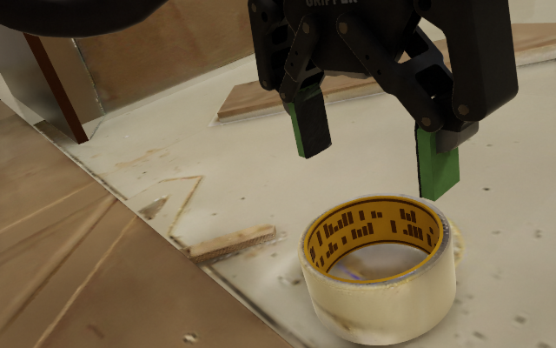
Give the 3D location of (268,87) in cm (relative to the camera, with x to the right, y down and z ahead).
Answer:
(-0.7, -5.7, 27.1)

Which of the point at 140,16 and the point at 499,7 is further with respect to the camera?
the point at 140,16

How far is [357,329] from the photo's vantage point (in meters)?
0.221

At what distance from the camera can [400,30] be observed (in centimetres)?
18.0

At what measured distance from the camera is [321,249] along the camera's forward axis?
0.886 ft

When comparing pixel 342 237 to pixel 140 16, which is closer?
pixel 140 16

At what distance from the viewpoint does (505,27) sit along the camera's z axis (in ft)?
0.525

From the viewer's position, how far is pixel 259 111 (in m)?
0.611

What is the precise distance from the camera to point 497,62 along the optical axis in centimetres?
16.0

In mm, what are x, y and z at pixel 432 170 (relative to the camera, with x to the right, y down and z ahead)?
(73, -1, 194)

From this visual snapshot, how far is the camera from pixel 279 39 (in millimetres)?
269

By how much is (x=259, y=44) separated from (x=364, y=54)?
0.090 metres

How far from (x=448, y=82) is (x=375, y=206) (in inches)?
4.27

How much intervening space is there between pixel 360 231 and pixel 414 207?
0.043 meters

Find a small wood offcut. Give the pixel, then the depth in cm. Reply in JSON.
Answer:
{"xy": [199, 253], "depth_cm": 32.7}

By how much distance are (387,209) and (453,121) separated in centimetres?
10.8

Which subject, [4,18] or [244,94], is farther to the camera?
[244,94]

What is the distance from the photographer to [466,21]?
0.489 ft

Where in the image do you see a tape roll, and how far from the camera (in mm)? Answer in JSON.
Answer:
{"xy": [401, 221], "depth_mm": 275}
